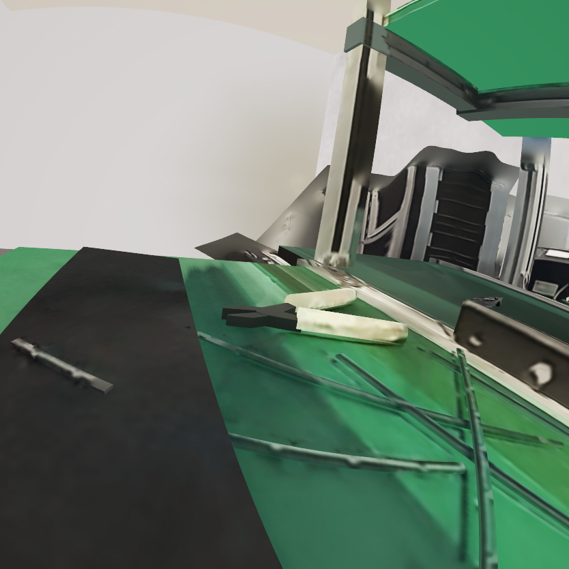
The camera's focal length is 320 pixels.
1. what depth is the spot at (527, 348) at
In mm, please. Format: JSON
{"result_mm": 147}
2. The spot at (103, 271): more than 300 mm from the lens or not? Format: JSON
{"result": false}
3. Which is the more faraway one, the spot at (72, 278) or the spot at (45, 323)? Format: JSON
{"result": "spot at (72, 278)"}
4. Is the spot at (550, 426) farther from the camera than the metal rail at (488, 342), or is it the other way around? Format: JSON
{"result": "metal rail at (488, 342)"}
